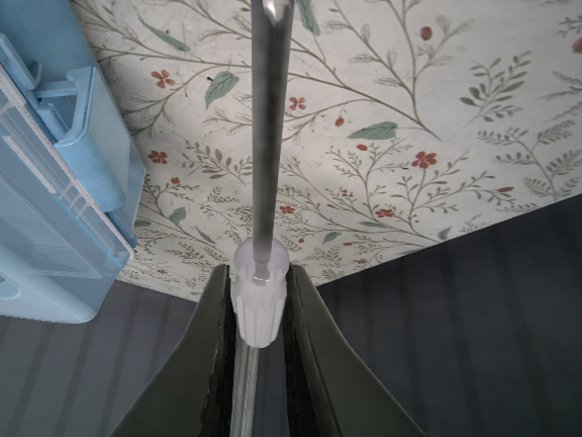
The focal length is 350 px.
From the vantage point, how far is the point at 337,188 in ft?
1.029

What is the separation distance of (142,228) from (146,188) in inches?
3.24

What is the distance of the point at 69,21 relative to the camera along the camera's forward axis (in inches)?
6.82

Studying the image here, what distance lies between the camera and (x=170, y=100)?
0.233 meters

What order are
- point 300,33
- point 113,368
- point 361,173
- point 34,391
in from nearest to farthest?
point 300,33 < point 361,173 < point 34,391 < point 113,368

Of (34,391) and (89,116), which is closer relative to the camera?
(89,116)

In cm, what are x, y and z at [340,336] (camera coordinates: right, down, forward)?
(1.1, 2.7, 8.3)

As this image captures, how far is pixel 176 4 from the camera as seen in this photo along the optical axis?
180mm

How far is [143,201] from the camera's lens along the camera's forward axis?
34.1 centimetres

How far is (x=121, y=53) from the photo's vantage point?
7.99 inches

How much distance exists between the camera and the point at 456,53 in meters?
0.205

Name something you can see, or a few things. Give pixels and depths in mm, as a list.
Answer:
- screwdriver (254, 278): 89 mm

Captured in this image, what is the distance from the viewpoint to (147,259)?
1.510 ft

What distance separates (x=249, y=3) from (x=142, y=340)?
0.549 m

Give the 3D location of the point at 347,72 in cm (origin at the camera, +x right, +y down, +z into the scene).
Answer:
(3.2, -8.6, 21.5)

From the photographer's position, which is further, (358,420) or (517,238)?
(517,238)

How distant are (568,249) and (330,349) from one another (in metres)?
0.368

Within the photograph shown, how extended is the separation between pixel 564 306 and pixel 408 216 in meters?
0.150
